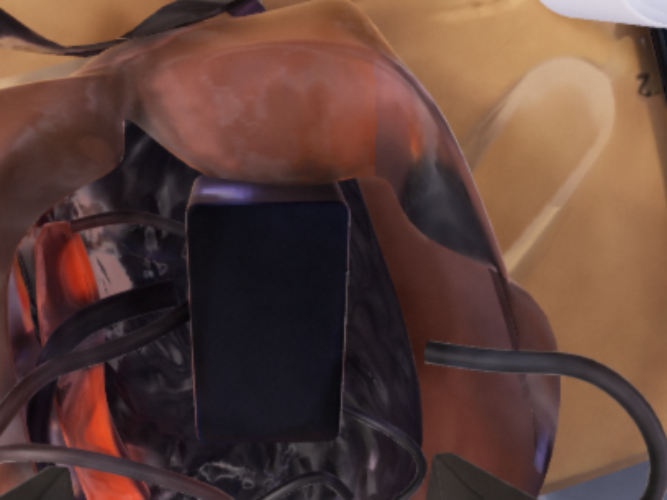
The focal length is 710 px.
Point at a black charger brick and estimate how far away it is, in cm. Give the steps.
Location: (290, 327)
Edge pixels: (190, 308), (345, 313)
Apparent size = sqrt((345 - 190)**2 + (313 - 308)**2) = 155 px
Real size ~ 3.4 cm
Distance from the camera = focal length * real size / apparent size = 710 * 3.4 / 155 = 15.6 cm
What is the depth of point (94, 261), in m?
0.22
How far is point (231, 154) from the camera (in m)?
0.16
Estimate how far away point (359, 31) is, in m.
0.14
